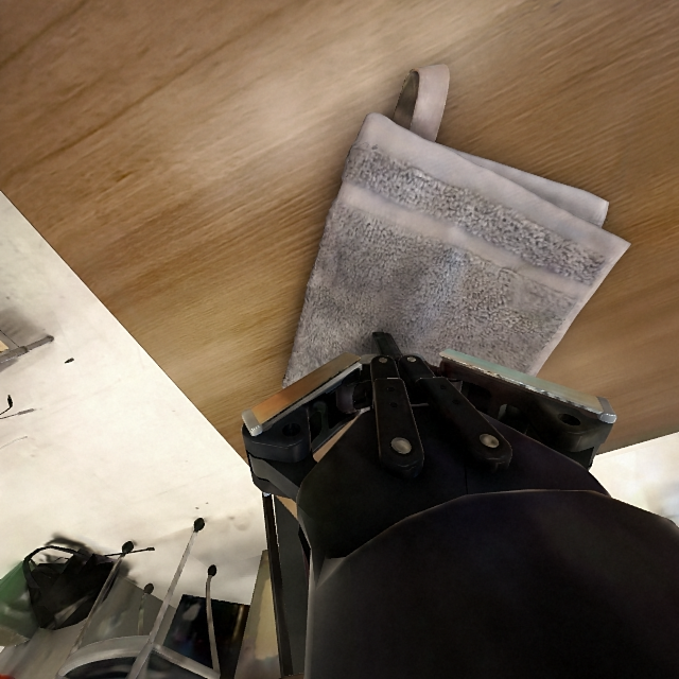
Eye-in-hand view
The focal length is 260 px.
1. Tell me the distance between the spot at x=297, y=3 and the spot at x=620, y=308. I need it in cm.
Roughly 26.8 centimetres
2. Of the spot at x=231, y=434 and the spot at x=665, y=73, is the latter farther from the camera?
No
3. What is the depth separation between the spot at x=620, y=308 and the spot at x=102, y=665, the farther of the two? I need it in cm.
Roughly 83.6 centimetres
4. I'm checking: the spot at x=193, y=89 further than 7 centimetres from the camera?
Yes
